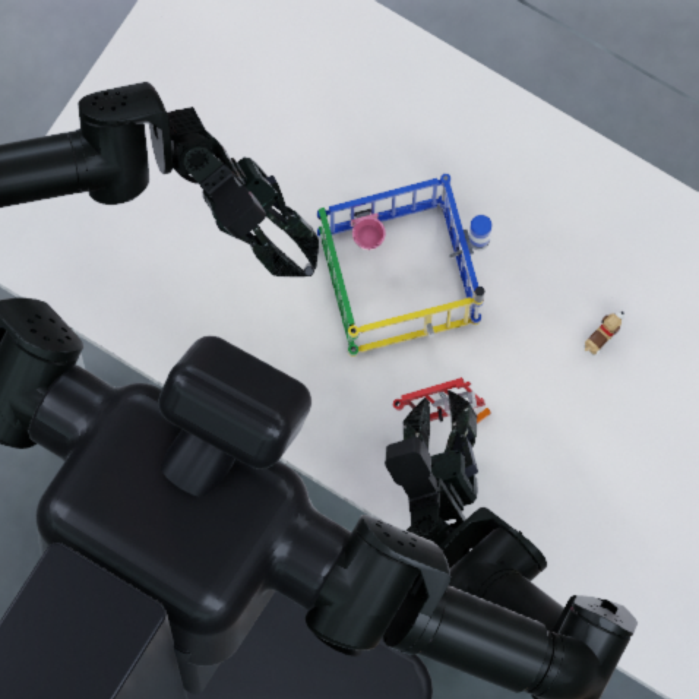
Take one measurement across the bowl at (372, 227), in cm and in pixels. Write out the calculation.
Real size: about 5.6 cm
Edge pixels: (358, 212), (376, 248)
Size in the image = sqrt((376 - 358)^2 + (248 - 212)^2) = 40 px
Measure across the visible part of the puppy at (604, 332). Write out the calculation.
Real size: about 6.6 cm
Edge pixels: (590, 352), (620, 311)
Size in the image = sqrt((620 - 590)^2 + (352 - 311)^2) = 51 px
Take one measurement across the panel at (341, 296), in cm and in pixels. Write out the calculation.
Real size: about 20.0 cm
Edge pixels: (320, 208), (356, 354)
Size in the image = sqrt((356 - 320)^2 + (354 - 208)^2) = 150 px
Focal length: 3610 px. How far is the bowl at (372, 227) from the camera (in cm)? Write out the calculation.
Distance from the camera = focal length * real size / size in the image = 3610 * 5.6 / 40 = 505.4 cm
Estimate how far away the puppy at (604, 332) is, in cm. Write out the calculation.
Distance from the camera = focal length * real size / size in the image = 3610 * 6.6 / 51 = 467.2 cm
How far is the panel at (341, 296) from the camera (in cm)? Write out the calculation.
Distance from the camera = focal length * real size / size in the image = 3610 * 20.0 / 150 = 481.3 cm
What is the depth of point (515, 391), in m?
4.715
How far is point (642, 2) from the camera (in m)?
5.692
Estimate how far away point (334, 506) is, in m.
5.490
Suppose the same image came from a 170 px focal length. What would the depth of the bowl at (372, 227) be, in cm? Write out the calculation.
Distance from the camera = focal length * real size / size in the image = 170 * 5.6 / 40 = 23.8 cm
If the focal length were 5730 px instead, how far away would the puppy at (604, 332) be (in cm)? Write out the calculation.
Distance from the camera = focal length * real size / size in the image = 5730 * 6.6 / 51 = 741.5 cm
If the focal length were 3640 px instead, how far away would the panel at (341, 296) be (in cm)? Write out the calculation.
Distance from the camera = focal length * real size / size in the image = 3640 * 20.0 / 150 = 485.3 cm
